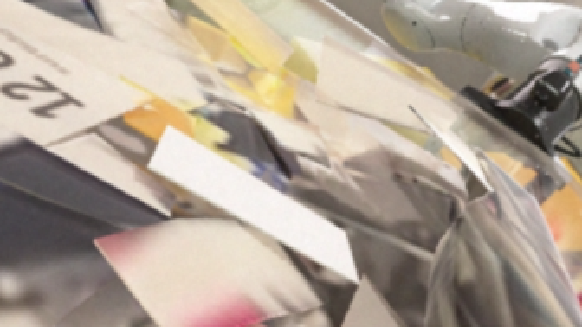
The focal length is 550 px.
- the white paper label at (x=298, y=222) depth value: 11.8 cm
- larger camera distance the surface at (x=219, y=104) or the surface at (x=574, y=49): The surface at (x=574, y=49)
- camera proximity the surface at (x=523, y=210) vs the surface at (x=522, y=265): The surface at (x=522, y=265)
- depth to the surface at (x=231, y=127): 14.9 cm
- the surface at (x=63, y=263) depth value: 7.7 cm
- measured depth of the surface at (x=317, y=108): 18.2 cm
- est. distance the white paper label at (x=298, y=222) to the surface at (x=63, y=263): 5.2 cm
